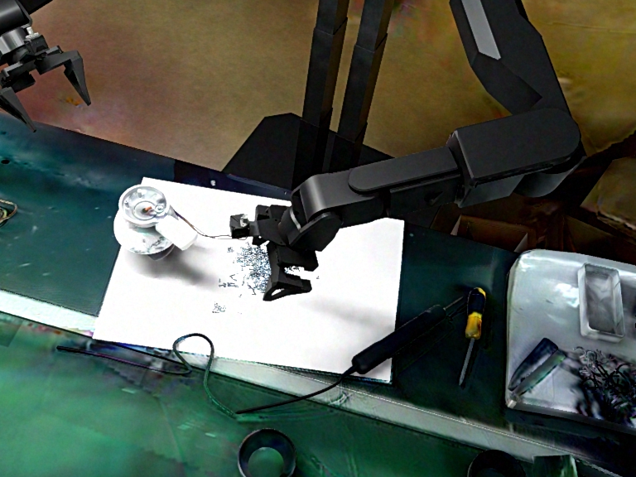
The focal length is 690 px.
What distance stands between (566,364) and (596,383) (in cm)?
5.5

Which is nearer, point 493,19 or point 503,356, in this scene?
point 493,19

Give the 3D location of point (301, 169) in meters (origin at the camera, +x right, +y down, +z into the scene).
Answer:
(-0.042, -0.179, 1.792)

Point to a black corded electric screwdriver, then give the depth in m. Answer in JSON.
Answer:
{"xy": [367, 361], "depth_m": 1.121}

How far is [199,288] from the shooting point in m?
1.20

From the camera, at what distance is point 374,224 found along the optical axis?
132.8 centimetres

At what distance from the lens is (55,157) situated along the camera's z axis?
133.5 cm

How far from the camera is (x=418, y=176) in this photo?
92.6cm

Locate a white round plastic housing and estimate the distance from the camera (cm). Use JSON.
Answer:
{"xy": [148, 199], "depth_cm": 115.7}

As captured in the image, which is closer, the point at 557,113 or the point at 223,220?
the point at 557,113

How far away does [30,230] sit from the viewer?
1233 millimetres

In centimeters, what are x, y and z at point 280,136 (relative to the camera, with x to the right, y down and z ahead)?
(-11.4, -31.0, 209.9)

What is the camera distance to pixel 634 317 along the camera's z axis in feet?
4.05

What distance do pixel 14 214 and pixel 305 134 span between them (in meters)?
0.71

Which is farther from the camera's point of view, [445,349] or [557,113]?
[445,349]

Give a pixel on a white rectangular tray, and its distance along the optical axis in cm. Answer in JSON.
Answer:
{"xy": [595, 311], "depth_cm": 122.9}

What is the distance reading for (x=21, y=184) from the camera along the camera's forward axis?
128.9 centimetres

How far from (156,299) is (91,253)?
151mm

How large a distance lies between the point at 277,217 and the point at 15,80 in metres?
0.51

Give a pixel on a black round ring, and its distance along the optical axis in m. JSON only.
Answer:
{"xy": [513, 464], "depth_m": 1.072}

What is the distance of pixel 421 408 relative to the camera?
1.12 metres
